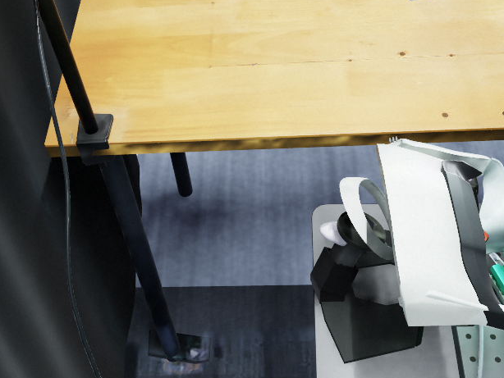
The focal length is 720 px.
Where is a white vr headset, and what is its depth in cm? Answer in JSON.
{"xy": [437, 265], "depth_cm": 62.4}
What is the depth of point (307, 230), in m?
1.88
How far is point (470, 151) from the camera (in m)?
2.00
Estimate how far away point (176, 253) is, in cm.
187.8
